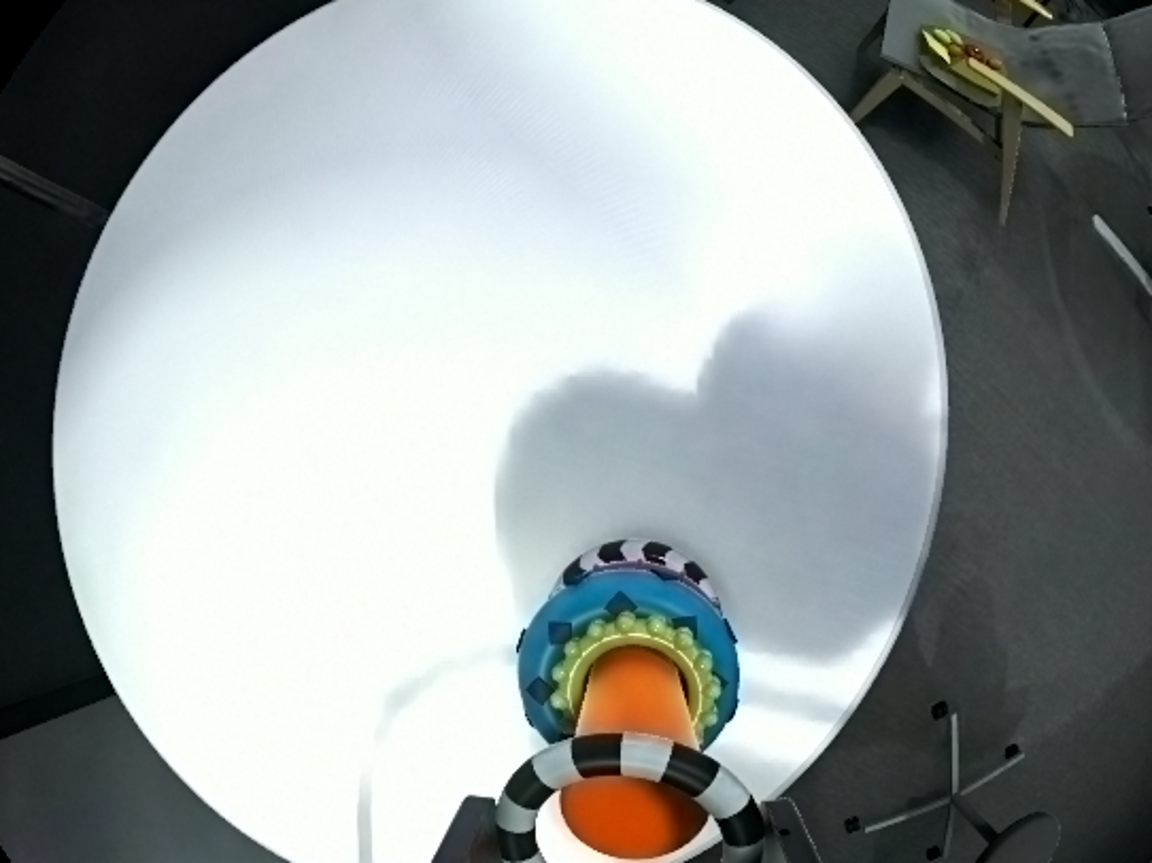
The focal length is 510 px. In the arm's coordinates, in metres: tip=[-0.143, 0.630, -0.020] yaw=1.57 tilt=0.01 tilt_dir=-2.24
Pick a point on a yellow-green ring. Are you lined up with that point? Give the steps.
Yellow-green ring: pixel (632, 634)
Spot straight below the gripper: (629, 792)
Error right in the image: about -0.001 m
Error up in the image: about 0.020 m
Image right, in the arm's axes = (cos(yaw), sin(yaw)) = (cos(1.57), sin(1.57)) = (0.001, 1.000)
Image up, in the arm's axes = (-sin(yaw), cos(yaw)) = (-1.000, 0.001)
Move = error right * image right + error up * image up = -0.001 * (0.001, 1.000) + 0.020 * (-1.000, 0.001) = (-0.020, -0.001) m
New position = tip + move = (-0.143, 0.630) + (-0.020, -0.001) = (-0.163, 0.629) m
Length of the move = sqrt((-0.020)^2 + (-0.001)^2) = 0.02002 m
Lined up (within 0.02 m)? 0.02002 >= 0.02, so no
